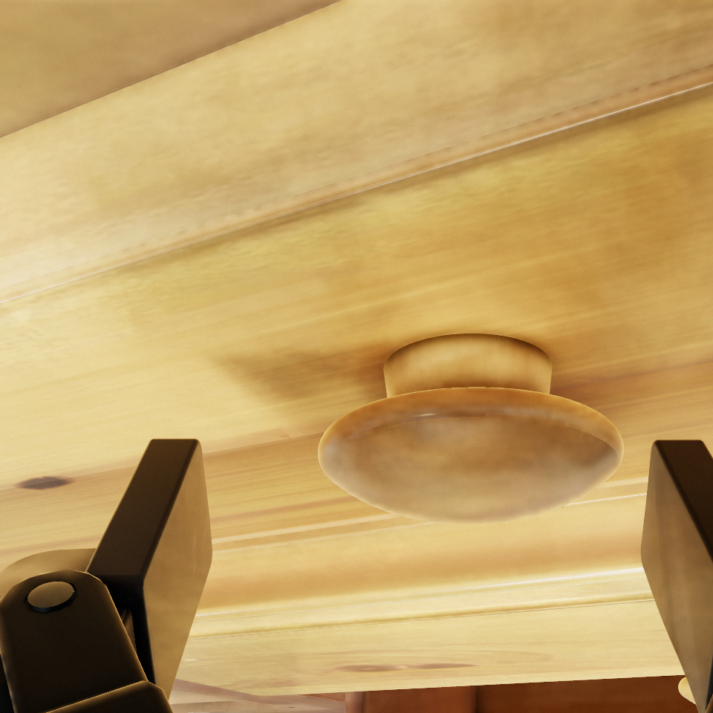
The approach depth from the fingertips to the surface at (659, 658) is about 15.6 cm.
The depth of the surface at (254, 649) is 36.3 cm.
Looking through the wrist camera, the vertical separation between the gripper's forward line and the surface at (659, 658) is 16.1 cm down.
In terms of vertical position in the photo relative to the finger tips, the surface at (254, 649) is further down.
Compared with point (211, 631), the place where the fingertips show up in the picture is higher.
